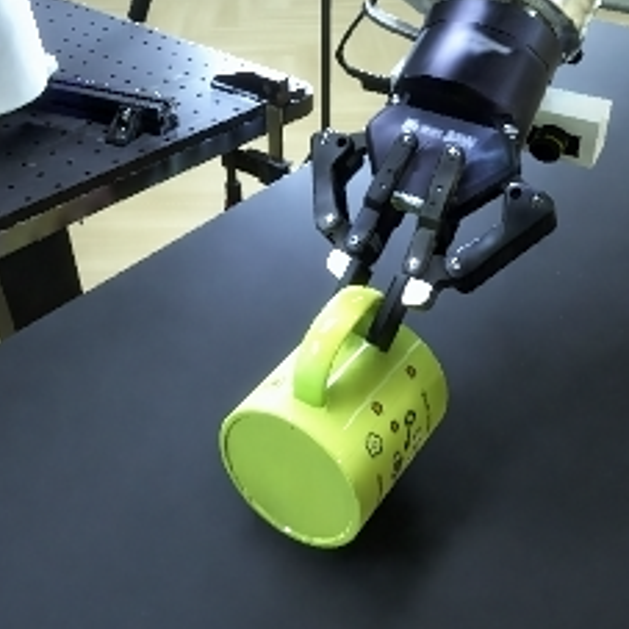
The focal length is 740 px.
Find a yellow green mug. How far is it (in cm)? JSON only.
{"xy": [281, 441], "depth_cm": 35.1}
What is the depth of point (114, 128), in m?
0.711
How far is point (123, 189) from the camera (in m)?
0.682
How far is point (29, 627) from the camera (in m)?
0.359
